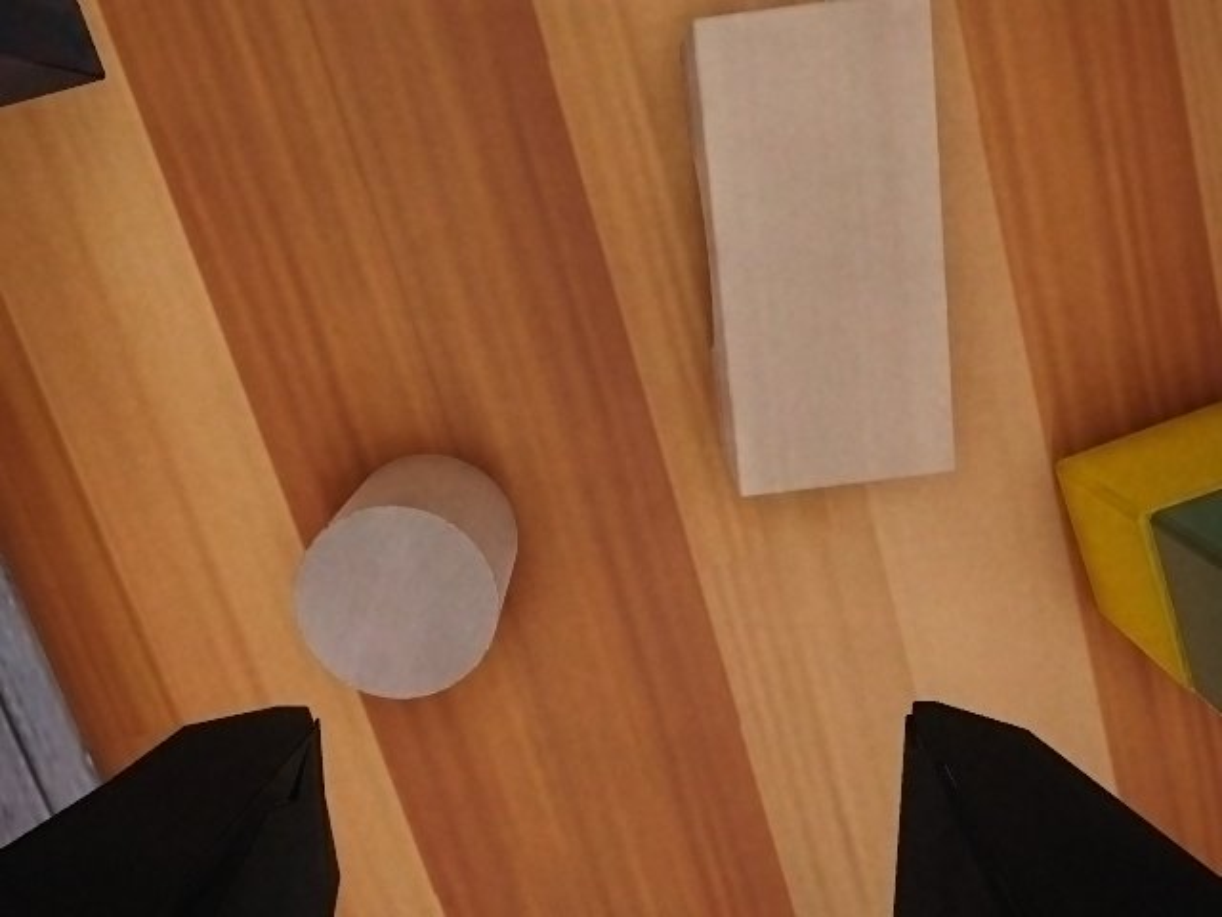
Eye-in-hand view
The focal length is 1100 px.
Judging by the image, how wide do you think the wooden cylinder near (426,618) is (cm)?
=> Around 3.8cm
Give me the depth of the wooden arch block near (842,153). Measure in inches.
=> Around 5.4in
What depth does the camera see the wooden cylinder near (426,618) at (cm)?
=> Around 15.0cm
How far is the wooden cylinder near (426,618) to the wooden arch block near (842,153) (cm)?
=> Around 8.2cm
